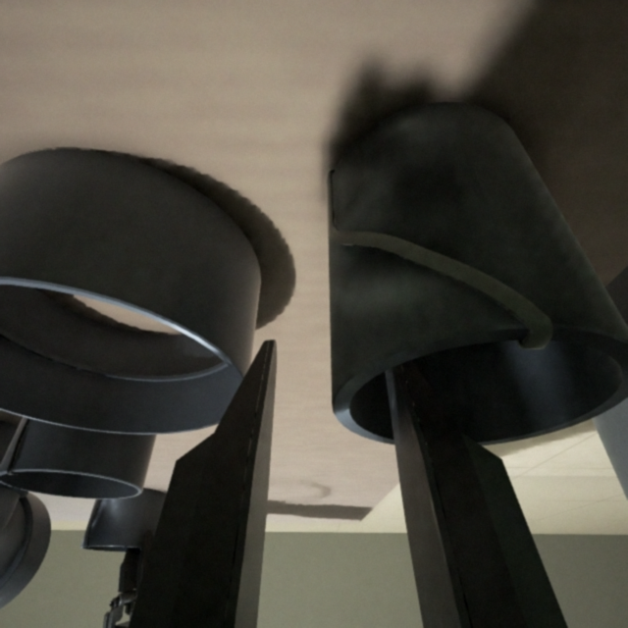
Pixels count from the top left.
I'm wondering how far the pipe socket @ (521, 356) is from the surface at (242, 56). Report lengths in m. 0.106 m.
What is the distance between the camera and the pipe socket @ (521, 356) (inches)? 4.1 in.
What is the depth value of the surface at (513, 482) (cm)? 108.9 cm.
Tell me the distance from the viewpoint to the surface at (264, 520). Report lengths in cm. 6.9 cm.
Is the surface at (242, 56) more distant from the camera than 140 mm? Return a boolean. False
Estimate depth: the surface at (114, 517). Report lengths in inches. 18.0 in.
